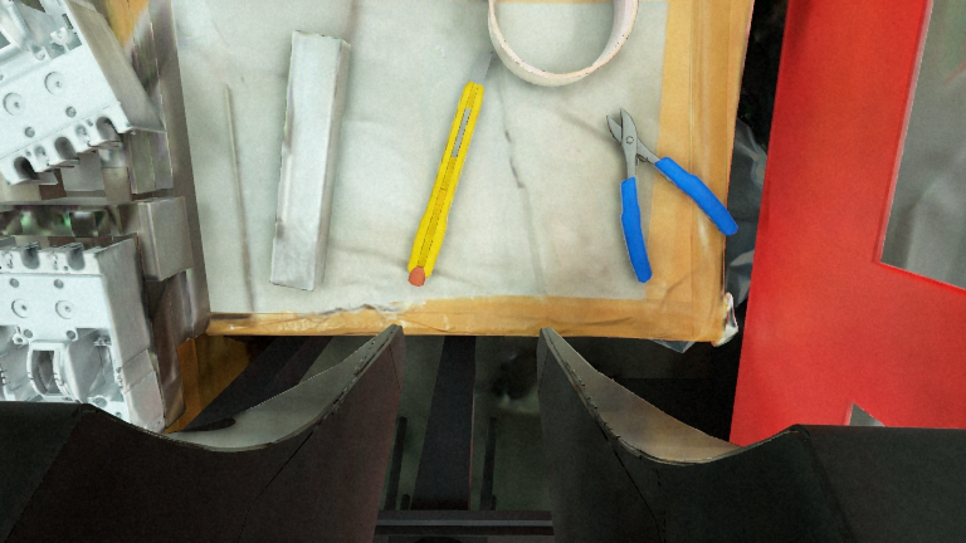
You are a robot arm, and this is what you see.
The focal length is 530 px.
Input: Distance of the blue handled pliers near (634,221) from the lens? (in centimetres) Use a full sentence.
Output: Relative to the camera, the blue handled pliers near (634,221) sits at a depth of 37.7 centimetres.
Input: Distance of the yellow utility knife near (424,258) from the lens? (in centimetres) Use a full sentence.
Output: Relative to the camera, the yellow utility knife near (424,258) sits at a depth of 38.8 centimetres.
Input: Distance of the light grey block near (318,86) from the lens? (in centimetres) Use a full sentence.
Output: Relative to the camera, the light grey block near (318,86) sits at a depth of 34.3 centimetres.
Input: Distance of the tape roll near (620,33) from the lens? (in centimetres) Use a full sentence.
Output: Relative to the camera, the tape roll near (620,33) sits at a depth of 32.2 centimetres.
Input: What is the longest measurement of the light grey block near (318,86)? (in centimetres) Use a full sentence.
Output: Taking its longest dimension, the light grey block near (318,86) measures about 16.9 centimetres.
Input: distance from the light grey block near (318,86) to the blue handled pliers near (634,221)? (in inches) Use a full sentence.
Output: A straight line from the light grey block near (318,86) to the blue handled pliers near (634,221) would be 9.1 inches long.
